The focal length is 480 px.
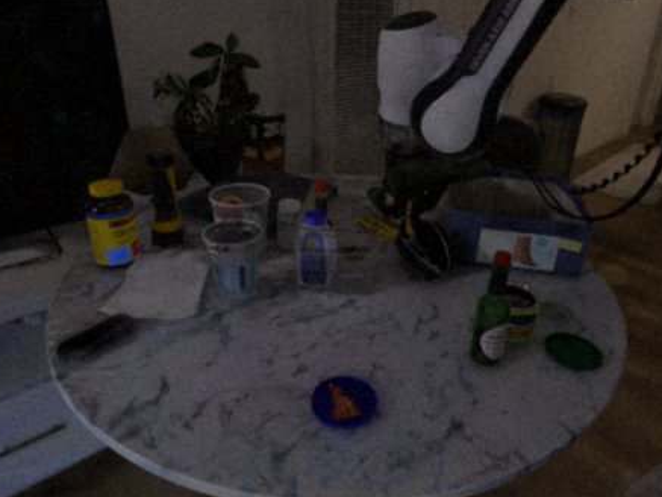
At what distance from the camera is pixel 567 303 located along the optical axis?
868mm

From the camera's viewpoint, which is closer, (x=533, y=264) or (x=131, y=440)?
(x=131, y=440)

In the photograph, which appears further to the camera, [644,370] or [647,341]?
[647,341]

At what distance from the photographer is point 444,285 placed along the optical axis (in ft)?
3.009

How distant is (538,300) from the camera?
2.512 feet

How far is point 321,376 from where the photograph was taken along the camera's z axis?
70.5cm

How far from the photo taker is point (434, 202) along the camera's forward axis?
778 millimetres

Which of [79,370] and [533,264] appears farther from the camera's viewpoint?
[533,264]

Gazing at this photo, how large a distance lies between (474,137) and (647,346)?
182.4 cm

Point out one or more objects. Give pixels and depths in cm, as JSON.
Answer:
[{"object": "white paper", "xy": [167, 296], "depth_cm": 87.3}, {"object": "container", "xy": [227, 240], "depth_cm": 79.5}, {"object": "green bottle", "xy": [491, 305], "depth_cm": 67.8}, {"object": "potted plant", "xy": [197, 140], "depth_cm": 140.8}]

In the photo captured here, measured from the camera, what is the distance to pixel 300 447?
601 millimetres

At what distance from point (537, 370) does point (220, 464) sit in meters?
0.456

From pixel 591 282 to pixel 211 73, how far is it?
1128 millimetres

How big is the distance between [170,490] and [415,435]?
1013 millimetres

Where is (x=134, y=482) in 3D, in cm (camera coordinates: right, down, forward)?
(-52.4, 62.4, 140.0)

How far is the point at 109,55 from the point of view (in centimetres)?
128.5

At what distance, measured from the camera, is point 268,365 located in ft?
2.374

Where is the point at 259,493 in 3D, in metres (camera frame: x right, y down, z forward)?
(-0.074, 0.261, 0.551)
